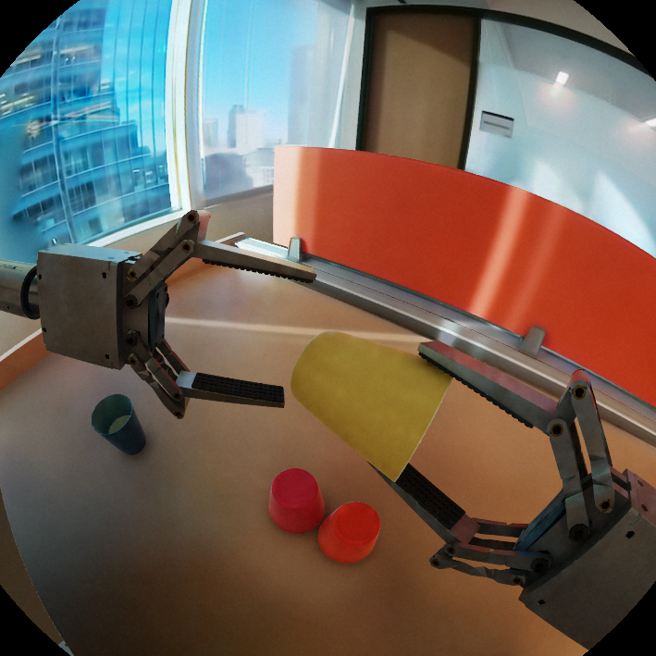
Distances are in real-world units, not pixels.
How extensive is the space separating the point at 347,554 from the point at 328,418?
0.229 m

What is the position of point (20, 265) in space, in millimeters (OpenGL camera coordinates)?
(-255, 54, -132)

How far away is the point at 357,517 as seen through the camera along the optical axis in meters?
0.258

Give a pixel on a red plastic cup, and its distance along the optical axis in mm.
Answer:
[348, 523], 252 mm

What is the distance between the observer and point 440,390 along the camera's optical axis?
128 mm

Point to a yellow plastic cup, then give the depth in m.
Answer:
[375, 406], 0.136 m

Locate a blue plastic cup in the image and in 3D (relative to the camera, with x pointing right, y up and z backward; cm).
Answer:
[121, 430], at (-29.2, -14.4, -31.1)

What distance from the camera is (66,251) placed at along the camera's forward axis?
138mm

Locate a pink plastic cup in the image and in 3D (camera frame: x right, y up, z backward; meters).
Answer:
[290,514], at (-0.043, -0.210, -0.271)

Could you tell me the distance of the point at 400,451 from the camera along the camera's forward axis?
125mm

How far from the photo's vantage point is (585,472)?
0.288ft

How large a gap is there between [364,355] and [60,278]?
0.702 ft

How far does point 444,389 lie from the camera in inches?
5.05

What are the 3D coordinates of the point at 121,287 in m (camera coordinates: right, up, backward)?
(-0.139, 0.028, -0.155)

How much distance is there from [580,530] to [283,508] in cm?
27.9

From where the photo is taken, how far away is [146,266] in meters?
0.153

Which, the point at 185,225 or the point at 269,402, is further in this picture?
the point at 269,402

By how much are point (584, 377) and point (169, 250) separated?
25.1cm

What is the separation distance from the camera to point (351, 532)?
244 mm

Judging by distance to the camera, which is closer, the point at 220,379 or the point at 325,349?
the point at 325,349

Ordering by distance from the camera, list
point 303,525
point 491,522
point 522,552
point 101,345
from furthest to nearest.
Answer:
point 303,525 → point 101,345 → point 491,522 → point 522,552
